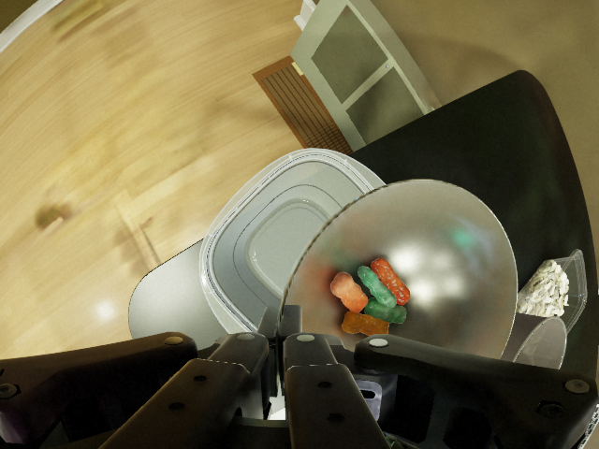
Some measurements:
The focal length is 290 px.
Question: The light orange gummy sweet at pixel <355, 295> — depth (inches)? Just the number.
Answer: 6.0

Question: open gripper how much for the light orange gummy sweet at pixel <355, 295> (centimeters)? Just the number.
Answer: 1.3

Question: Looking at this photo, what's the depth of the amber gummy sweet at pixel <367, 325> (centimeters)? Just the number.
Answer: 15.4

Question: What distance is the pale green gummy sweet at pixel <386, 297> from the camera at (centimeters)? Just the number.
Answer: 15.7

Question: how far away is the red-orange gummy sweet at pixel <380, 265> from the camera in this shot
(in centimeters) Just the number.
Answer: 15.7

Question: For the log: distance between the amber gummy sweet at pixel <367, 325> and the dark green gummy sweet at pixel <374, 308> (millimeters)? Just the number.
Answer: 11

